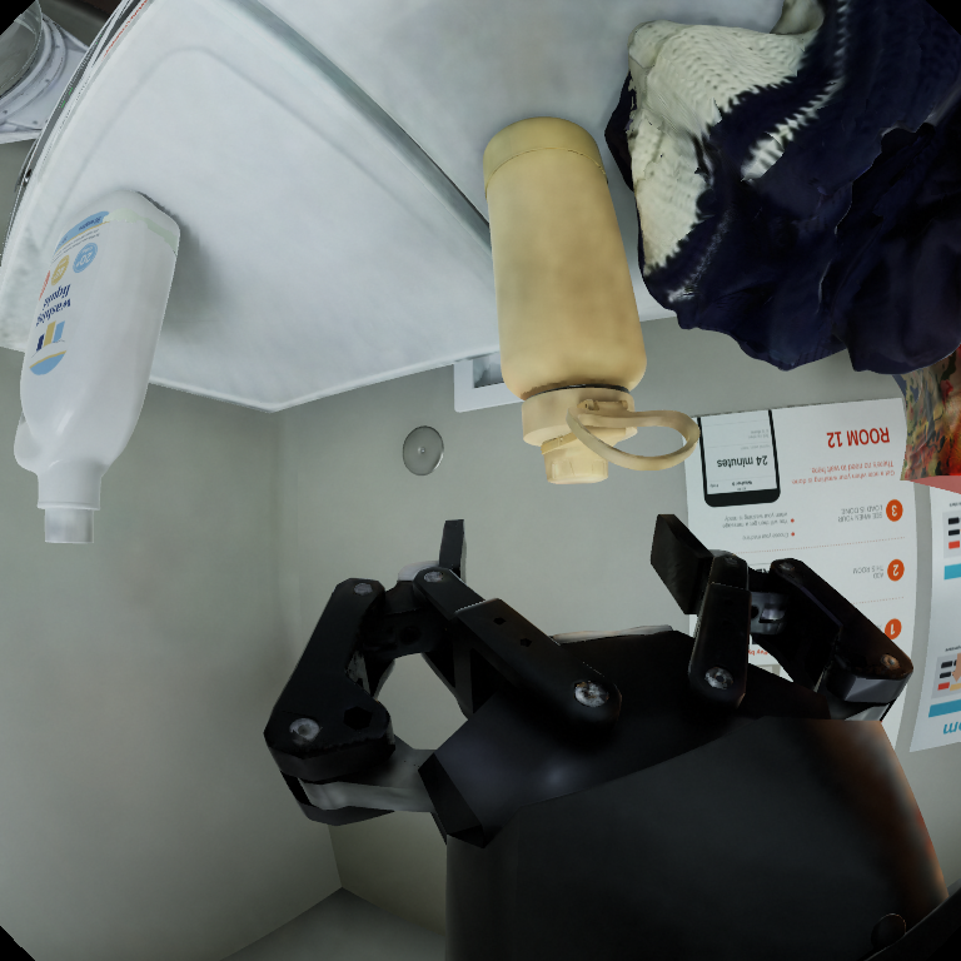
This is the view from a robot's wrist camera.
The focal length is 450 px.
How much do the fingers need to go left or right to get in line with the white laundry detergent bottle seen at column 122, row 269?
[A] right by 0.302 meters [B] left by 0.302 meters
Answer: [B] left by 0.302 meters
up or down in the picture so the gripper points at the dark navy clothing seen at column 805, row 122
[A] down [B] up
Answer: [B] up
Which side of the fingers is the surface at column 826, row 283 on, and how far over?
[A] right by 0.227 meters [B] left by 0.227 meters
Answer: [A] right by 0.227 meters
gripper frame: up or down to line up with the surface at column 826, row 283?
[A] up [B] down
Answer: [A] up
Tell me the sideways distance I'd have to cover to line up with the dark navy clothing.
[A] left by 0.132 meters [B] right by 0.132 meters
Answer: [B] right by 0.132 meters
